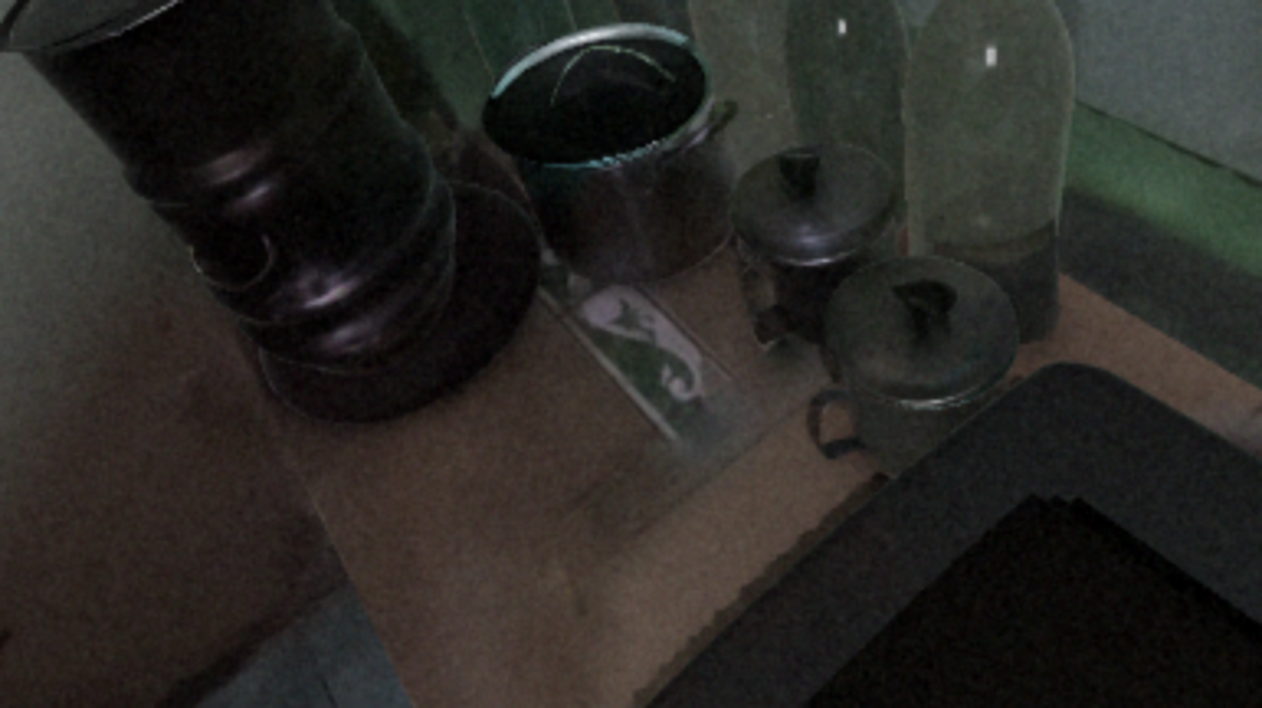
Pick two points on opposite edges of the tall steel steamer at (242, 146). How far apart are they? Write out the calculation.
True size ≈ 19.6 cm
Opposite edges: (161, 217), (363, 43)
Size in pixels = sqrt((363 - 161)^2 + (217 - 43)^2) = 267 px
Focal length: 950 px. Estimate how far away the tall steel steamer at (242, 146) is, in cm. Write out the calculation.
Depth = focal length * true size / size in pixels = 950 * 19.6 / 267 = 69.7 cm
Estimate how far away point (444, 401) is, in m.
0.815
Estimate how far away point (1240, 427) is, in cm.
61.6
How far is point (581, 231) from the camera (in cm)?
79.8
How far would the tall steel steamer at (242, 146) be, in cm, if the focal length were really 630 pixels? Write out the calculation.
Depth = focal length * true size / size in pixels = 630 * 19.6 / 267 = 46.2 cm
